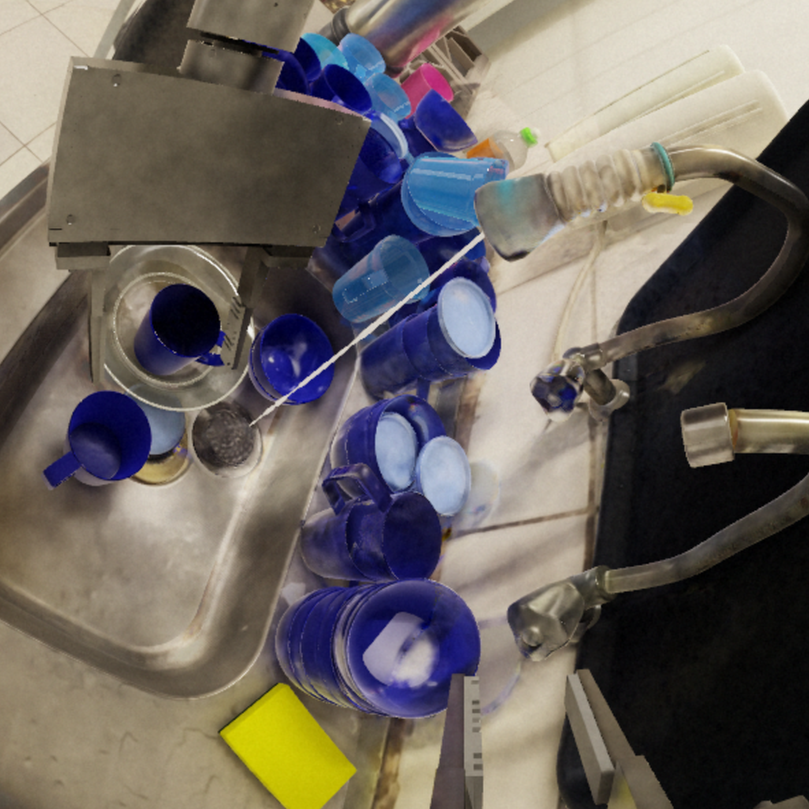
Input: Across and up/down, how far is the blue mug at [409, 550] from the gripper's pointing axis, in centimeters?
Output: 6.6 to the left, 6.9 down
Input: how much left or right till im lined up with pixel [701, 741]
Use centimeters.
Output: 11.6 to the right
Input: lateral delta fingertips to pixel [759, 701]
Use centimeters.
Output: 13.5 to the right
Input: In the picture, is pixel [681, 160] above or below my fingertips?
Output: Above.
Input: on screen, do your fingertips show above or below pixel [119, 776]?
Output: Above.
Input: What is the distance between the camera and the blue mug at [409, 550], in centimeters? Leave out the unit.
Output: 46.8
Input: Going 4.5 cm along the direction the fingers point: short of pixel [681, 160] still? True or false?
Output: True.
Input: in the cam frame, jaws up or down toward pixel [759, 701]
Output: down
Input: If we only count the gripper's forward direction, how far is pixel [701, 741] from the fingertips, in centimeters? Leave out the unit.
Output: 9.0
